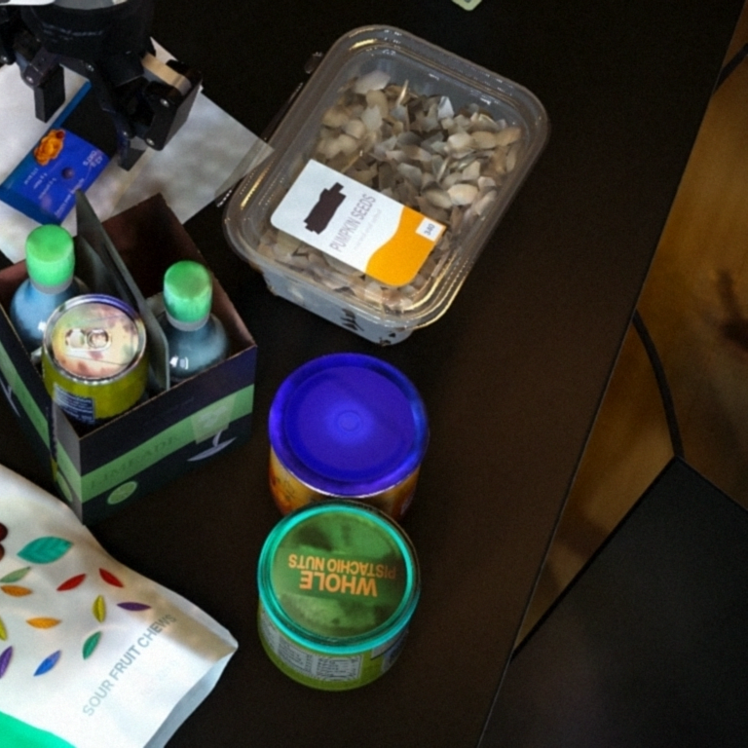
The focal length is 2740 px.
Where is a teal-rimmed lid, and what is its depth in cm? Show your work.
Pixel: (337, 549)
Edges: (258, 576), (420, 576)
Span in the image = 420 - 258 = 162 px
Actual span ≈ 8.7 cm
Depth = focal length · actual span / span in the image = 2740 · 8.7 / 162 = 147.1 cm
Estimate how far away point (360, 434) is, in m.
1.503
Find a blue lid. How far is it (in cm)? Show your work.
Pixel: (338, 414)
Edges: (268, 424), (429, 424)
Span in the image = 429 - 268 = 161 px
Actual span ≈ 8.8 cm
Depth = focal length · actual span / span in the image = 2740 · 8.8 / 161 = 149.8 cm
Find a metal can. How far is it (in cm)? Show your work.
Pixel: (105, 386)
Edges: (44, 390), (148, 380)
Span in the image = √((148 - 44)² + (390 - 380)²) = 104 px
Actual span ≈ 5.5 cm
Depth = focal length · actual span / span in the image = 2740 · 5.5 / 104 = 144.9 cm
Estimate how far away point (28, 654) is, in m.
1.470
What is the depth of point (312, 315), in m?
1.613
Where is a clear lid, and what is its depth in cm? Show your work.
Pixel: (382, 239)
Edges: (287, 113), (487, 234)
Span in the image = √((487 - 287)² + (234 - 113)²) = 234 px
Actual span ≈ 14.0 cm
Depth = focal length · actual span / span in the image = 2740 · 14.0 / 234 = 163.9 cm
